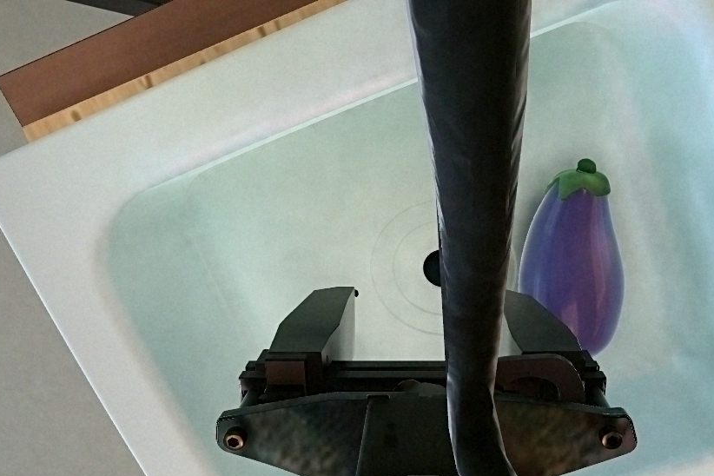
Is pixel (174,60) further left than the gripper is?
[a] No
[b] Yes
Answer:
b
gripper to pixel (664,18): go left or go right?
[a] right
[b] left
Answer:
a
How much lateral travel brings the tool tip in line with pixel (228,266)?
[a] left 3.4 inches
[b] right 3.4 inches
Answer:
a
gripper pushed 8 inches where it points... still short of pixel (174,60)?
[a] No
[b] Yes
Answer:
a
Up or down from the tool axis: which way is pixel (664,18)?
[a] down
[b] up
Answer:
b
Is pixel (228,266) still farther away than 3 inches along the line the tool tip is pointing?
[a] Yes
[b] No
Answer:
b
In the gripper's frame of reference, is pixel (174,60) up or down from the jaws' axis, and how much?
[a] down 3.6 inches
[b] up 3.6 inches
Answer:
b
